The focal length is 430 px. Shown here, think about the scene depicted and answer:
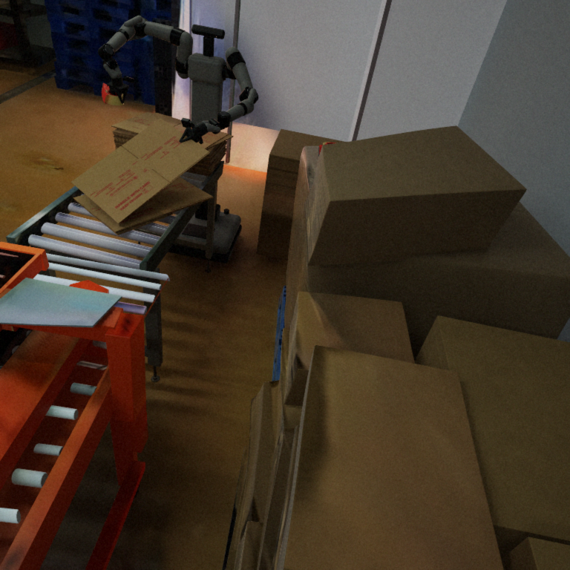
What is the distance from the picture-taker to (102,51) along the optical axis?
2222mm

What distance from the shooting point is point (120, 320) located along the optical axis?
114.6 cm

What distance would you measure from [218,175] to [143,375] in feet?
5.12

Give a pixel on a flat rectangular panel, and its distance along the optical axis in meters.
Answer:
(24, 309), 1.107 meters

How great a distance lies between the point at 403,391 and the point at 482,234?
79.3 cm

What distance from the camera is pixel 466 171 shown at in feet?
4.92

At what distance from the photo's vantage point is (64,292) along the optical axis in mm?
1185

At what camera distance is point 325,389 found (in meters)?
1.02

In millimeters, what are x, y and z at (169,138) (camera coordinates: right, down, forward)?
(-550, -699, 2053)

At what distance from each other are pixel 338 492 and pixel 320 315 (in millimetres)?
679

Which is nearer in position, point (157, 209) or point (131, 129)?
point (157, 209)

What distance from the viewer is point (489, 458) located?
0.98 m

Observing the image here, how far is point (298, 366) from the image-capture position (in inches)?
49.42

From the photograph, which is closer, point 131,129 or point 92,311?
point 92,311

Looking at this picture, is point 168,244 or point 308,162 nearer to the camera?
point 168,244

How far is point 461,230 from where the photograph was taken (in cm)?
149.9

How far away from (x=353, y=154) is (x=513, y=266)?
0.71m

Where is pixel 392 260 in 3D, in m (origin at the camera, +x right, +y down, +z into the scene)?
(0.374, -0.084, 1.501)
